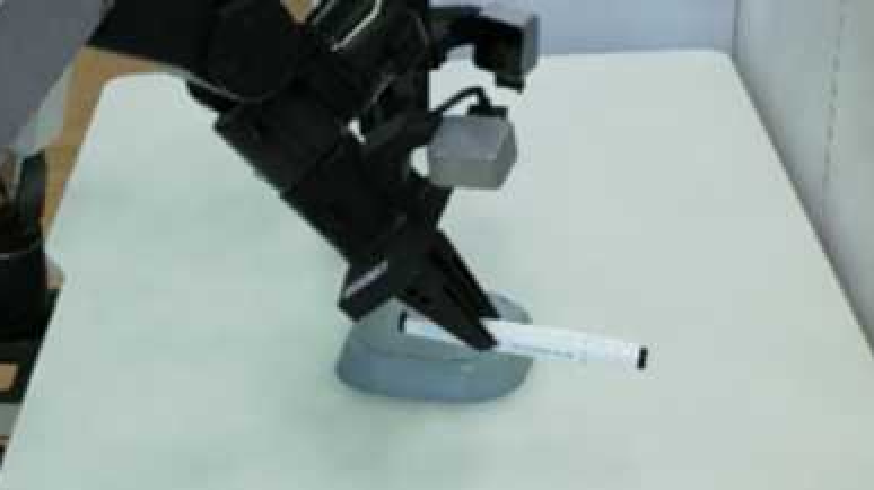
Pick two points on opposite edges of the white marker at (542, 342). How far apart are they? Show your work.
Physical size ≈ 5.5 cm
Opposite edges: (492, 335), (584, 349)
Apparent size = √((584 − 492)² + (349 − 335)²) = 93 px
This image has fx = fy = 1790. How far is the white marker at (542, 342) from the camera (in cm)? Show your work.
Distance = focal length × physical size ÷ apparent size = 1790 × 5.5 ÷ 93 = 105.9 cm
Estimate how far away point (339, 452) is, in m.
1.13
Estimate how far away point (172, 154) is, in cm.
157.8
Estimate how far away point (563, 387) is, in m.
1.18
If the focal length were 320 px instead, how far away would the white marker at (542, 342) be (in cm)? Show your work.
Distance = focal length × physical size ÷ apparent size = 320 × 5.5 ÷ 93 = 18.9 cm
